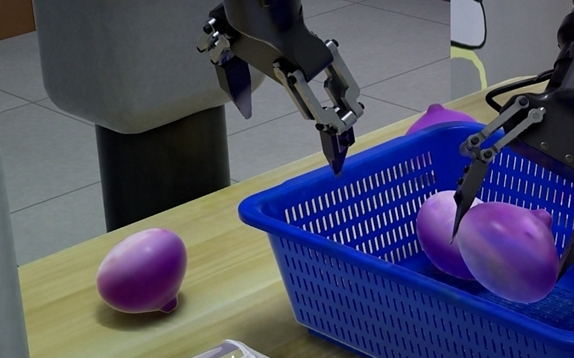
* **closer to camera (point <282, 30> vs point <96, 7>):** point <282, 30>
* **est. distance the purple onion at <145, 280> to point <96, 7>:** 0.30 m
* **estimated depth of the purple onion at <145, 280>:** 1.17 m
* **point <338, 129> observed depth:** 0.97 m
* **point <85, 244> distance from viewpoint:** 1.34 m
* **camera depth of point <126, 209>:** 1.48 m
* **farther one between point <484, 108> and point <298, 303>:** point <484, 108>
